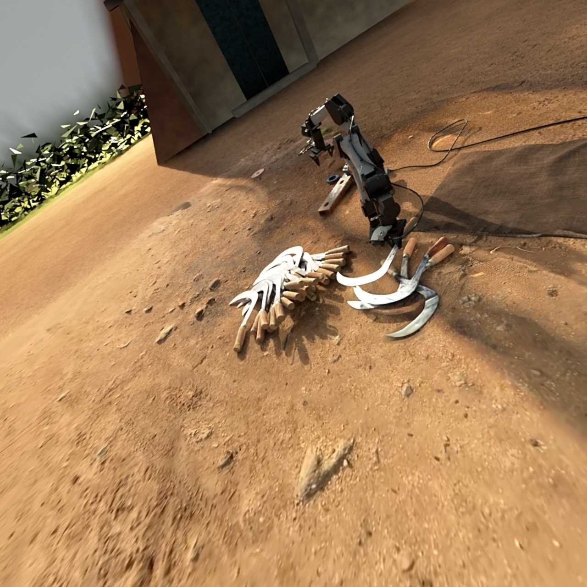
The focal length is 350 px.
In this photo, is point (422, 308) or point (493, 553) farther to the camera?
point (422, 308)

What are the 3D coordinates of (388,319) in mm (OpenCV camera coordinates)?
(317, 86, 1157)

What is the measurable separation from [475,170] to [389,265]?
2.409 feet

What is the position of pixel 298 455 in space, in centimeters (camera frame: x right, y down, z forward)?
(1.3, 43.8, 94.2)

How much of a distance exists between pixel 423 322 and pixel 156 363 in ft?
4.043

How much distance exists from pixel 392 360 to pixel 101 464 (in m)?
1.139

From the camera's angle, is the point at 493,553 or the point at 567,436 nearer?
the point at 493,553

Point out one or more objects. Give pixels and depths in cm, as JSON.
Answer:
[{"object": "finished sickle", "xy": [437, 247], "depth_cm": 126.8}]

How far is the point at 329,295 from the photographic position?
1.410m

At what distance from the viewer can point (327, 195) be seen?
2149 millimetres

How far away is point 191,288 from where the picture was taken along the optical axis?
2.087 metres

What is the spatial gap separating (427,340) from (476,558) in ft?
1.722

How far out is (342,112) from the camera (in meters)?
1.679

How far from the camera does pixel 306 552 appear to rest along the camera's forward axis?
759 mm

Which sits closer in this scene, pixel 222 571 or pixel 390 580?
pixel 390 580

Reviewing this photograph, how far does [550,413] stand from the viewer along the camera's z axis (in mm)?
740

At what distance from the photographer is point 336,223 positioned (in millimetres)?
1837

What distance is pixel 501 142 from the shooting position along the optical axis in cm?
164.5
